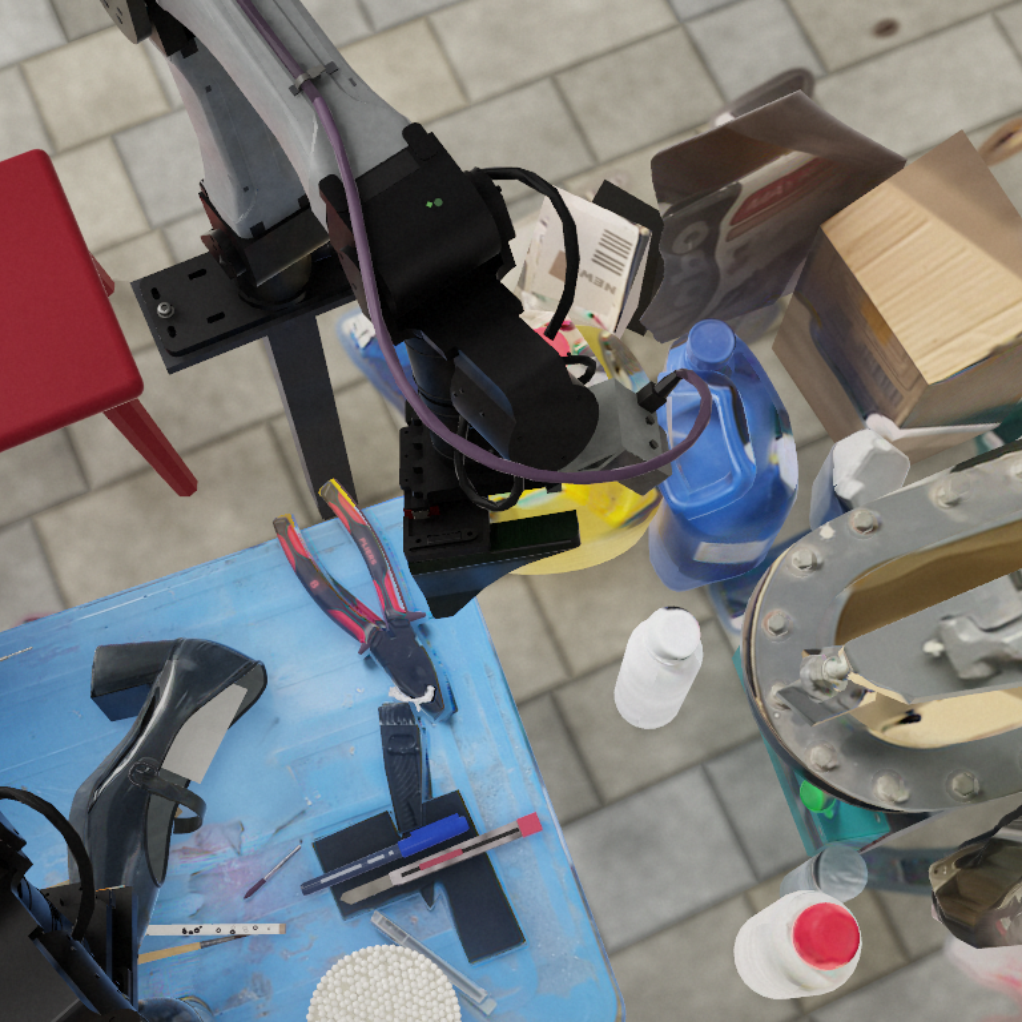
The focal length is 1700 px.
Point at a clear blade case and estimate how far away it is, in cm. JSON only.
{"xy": [479, 992], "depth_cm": 118.1}
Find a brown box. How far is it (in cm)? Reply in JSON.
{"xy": [930, 350], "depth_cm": 159.7}
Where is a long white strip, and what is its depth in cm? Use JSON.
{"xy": [250, 926], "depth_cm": 118.8}
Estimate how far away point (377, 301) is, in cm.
84.2
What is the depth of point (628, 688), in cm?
166.5
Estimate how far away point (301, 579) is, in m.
1.26
